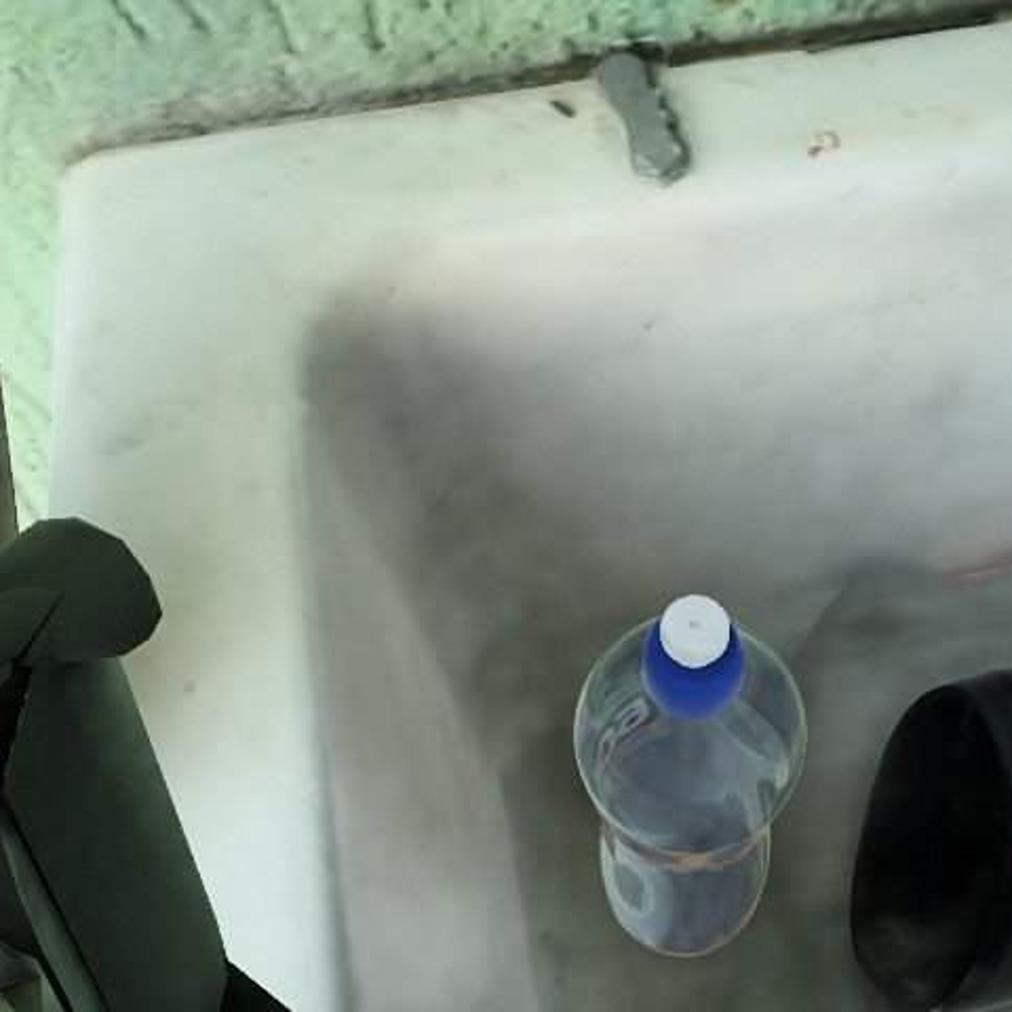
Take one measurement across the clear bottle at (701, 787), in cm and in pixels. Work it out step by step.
Physical size ~ 5.5 cm
Opposite edges: (584, 781), (790, 793)
Apparent size = sqrt((790 - 584)**2 + (793 - 781)**2) = 206 px
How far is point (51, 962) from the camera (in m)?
0.084
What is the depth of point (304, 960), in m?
0.211
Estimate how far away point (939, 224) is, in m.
0.318
